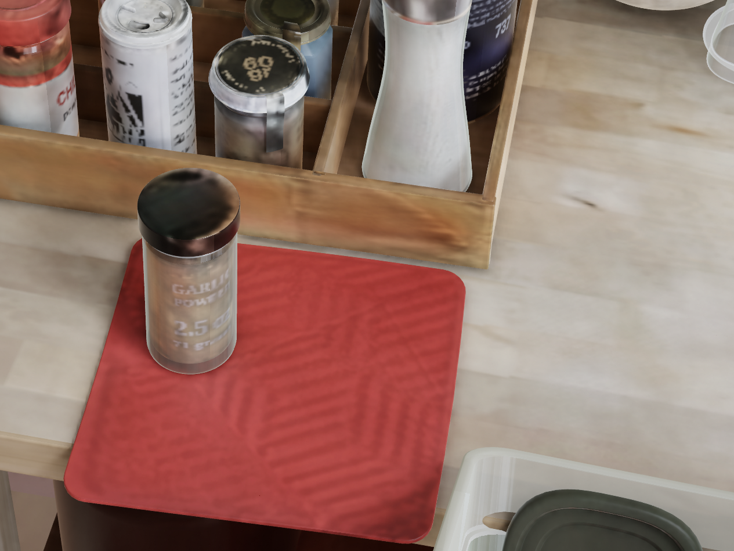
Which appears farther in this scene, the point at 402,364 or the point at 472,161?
the point at 472,161

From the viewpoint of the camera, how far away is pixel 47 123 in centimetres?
110.4

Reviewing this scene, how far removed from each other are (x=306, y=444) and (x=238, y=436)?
3.5 cm

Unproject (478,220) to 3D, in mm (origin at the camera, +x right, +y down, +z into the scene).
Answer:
(60, -30, 1075)

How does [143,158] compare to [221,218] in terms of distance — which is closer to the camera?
[221,218]

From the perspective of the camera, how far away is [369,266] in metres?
1.098

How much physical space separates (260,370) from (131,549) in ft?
0.891

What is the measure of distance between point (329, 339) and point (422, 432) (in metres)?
0.079

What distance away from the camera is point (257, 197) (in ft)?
3.577

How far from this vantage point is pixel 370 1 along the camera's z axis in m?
1.145

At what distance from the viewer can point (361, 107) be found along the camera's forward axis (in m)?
1.177

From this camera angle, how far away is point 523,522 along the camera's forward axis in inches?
38.31

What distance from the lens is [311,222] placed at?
1098 mm

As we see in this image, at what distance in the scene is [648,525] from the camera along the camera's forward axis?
967 mm

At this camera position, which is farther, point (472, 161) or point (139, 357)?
point (472, 161)

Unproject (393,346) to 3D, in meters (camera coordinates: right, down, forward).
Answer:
(0.014, 0.038, 1.058)

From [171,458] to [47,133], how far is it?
20.7 cm
